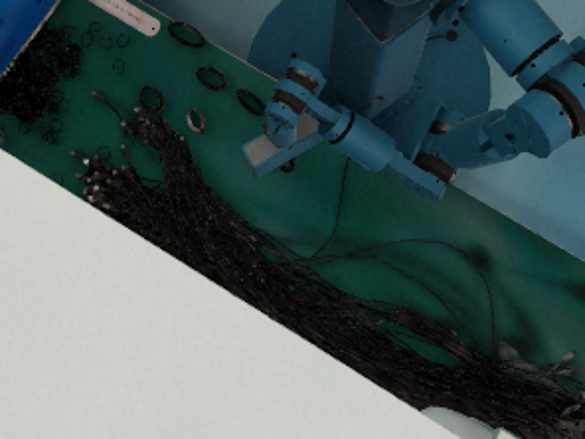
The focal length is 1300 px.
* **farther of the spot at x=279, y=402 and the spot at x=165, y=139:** The spot at x=165, y=139.
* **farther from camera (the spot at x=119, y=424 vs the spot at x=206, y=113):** The spot at x=206, y=113.
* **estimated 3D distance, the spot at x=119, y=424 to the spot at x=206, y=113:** 2.8 ft.
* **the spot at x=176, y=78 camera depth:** 8.1 ft.
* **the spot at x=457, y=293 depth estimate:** 7.8 ft.
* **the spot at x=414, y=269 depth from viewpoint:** 7.9 ft.
